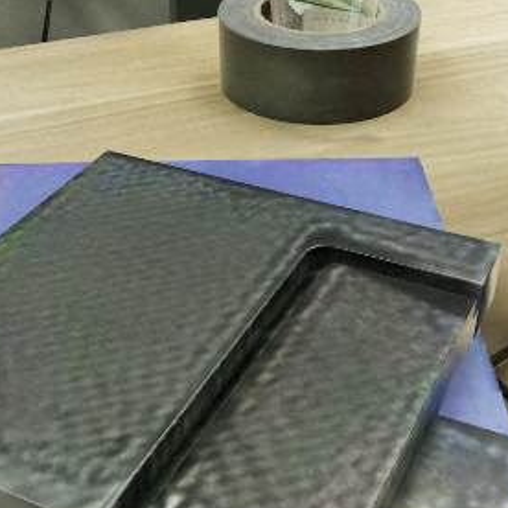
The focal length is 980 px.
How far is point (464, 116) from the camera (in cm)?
60.4
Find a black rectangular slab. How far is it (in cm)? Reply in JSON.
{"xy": [236, 407], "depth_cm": 24.7}
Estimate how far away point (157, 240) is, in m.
0.309
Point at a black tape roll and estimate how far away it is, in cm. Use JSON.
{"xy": [291, 92], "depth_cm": 58.5}
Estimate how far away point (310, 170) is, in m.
0.384
